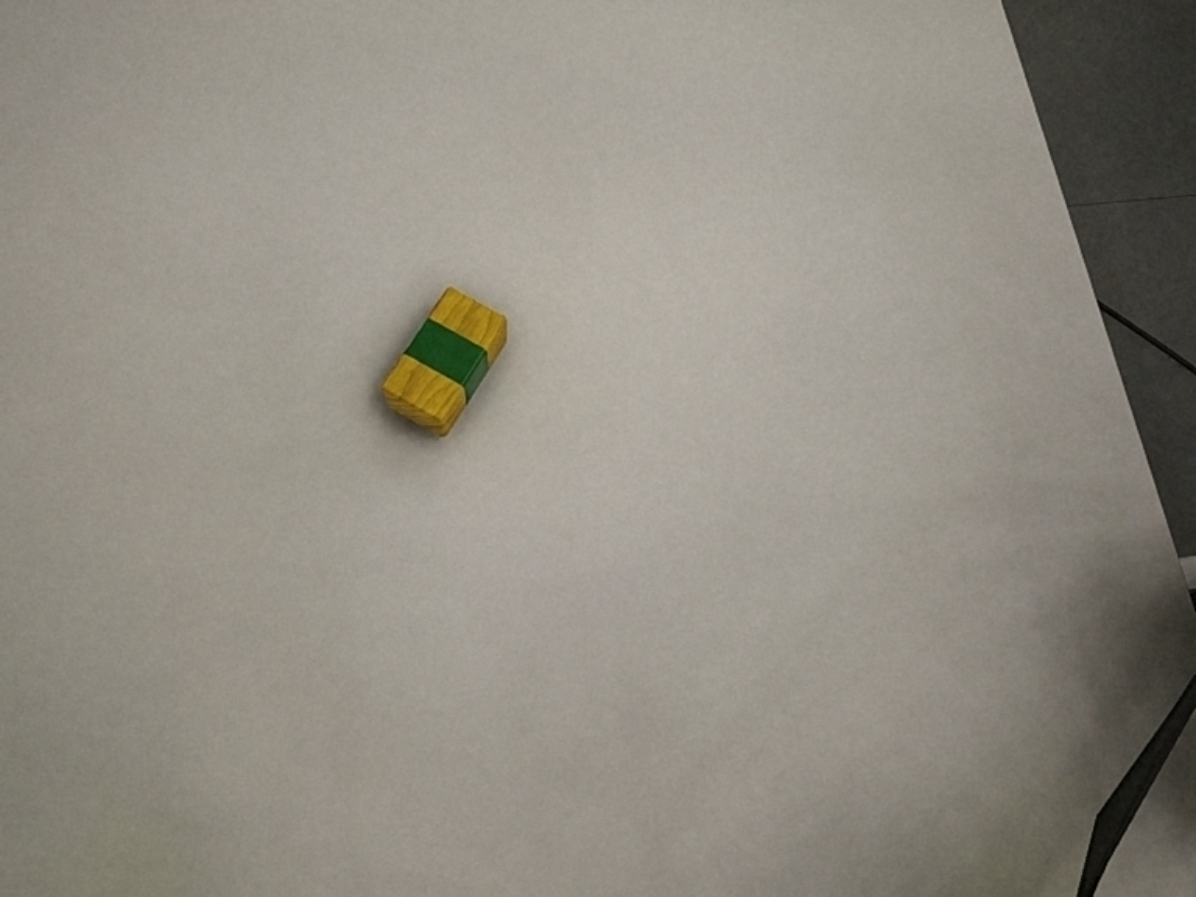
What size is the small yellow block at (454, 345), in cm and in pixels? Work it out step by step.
Real size: about 4.9 cm
Edges: (408, 418), (482, 303)
Size in the image = sqrt((482 - 408)^2 + (418 - 303)^2) = 137 px
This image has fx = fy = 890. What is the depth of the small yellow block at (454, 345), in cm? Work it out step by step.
Distance = focal length * real size / size in the image = 890 * 4.9 / 137 = 31.8 cm
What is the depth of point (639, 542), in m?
0.323
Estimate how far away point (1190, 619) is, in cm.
33.6
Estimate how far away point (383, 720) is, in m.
0.298
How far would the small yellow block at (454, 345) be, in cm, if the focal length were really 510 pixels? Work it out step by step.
Distance = focal length * real size / size in the image = 510 * 4.9 / 137 = 18.2 cm
